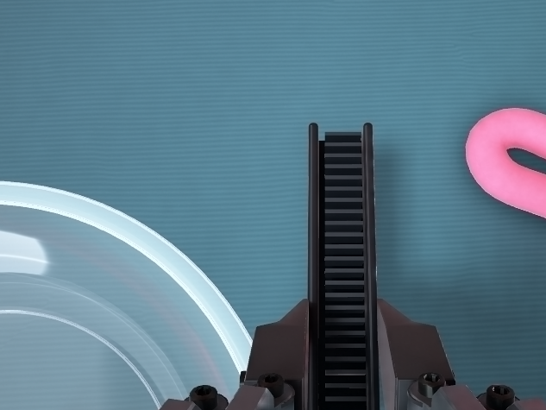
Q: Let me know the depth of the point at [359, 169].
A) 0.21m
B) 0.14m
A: A) 0.21m
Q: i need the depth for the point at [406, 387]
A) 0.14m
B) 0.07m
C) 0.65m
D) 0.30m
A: A) 0.14m
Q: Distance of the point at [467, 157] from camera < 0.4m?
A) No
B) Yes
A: B) Yes
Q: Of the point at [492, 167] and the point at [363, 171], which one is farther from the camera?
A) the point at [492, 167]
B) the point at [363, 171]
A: A) the point at [492, 167]
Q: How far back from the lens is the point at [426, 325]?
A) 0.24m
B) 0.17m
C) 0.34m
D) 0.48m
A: B) 0.17m
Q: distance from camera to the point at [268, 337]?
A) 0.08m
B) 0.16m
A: B) 0.16m
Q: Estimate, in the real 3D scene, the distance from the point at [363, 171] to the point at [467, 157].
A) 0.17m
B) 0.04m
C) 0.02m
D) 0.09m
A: D) 0.09m
